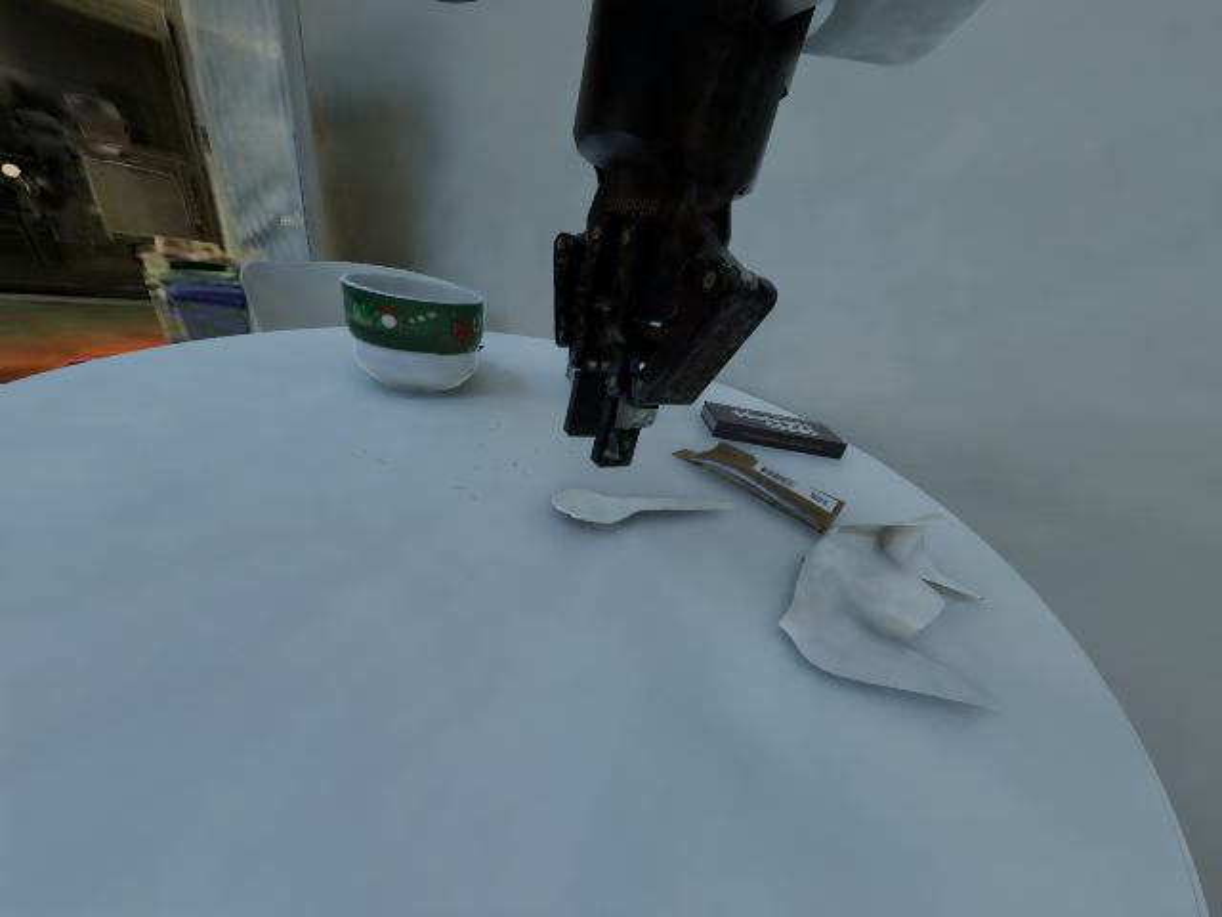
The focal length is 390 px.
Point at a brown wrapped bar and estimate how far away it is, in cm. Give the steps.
Position in the image: (728, 459)
Edges: (702, 451), (835, 519)
Apparent span = sqrt((835 - 702)**2 + (519 - 451)**2) = 149 px
Physical span ~ 11.7 cm
Depth = focal length * physical span / apparent span = 390 * 11.7 / 149 = 30.6 cm
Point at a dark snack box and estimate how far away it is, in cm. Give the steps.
Position in the image: (774, 438)
Edges: (701, 417), (847, 445)
Apparent span = sqrt((847 - 701)**2 + (445 - 417)**2) = 149 px
Physical span ~ 16.4 cm
Depth = focal length * physical span / apparent span = 390 * 16.4 / 149 = 42.9 cm
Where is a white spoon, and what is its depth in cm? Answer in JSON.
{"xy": [600, 507], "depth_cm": 26.4}
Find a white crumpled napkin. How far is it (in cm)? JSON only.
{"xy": [831, 616], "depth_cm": 21.2}
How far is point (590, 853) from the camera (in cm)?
11.4
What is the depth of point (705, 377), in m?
0.15
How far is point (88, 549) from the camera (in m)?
0.17
